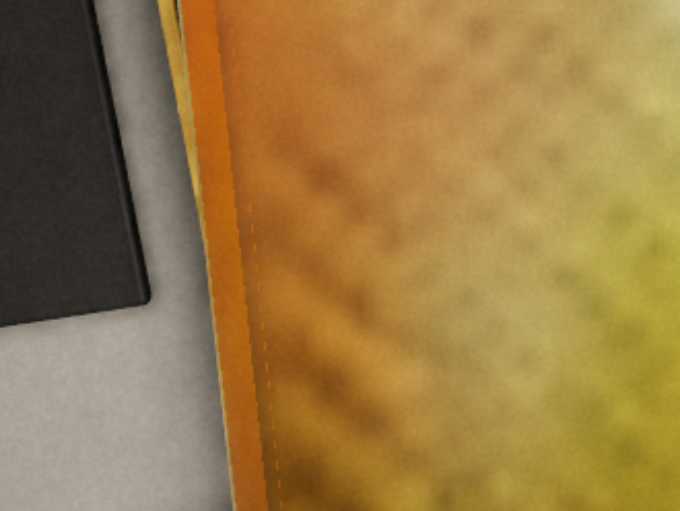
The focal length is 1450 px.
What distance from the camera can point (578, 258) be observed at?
93 mm

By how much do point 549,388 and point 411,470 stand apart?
0.42 inches

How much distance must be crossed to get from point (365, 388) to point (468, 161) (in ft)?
0.054

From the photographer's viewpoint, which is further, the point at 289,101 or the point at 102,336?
the point at 102,336

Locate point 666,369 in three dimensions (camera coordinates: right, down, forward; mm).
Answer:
(21, 7, 94)

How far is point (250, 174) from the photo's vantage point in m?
0.095

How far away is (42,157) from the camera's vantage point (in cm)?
75.9

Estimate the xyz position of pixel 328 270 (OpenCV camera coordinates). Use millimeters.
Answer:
(-1, 1, 95)

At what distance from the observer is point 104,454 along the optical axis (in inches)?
31.23

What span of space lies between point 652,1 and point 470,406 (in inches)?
1.12

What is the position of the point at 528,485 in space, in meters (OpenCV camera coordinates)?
(0.013, 0.015, 0.096)

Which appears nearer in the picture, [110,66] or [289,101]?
[289,101]

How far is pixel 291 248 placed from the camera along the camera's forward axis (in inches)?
3.74

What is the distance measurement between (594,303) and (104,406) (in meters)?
0.714

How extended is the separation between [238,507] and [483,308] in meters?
0.023

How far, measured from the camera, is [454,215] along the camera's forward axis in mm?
93

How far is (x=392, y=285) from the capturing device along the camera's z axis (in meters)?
0.095

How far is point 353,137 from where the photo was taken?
3.68 inches

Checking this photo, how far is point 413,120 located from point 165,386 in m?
0.703

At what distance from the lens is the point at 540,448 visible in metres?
0.095
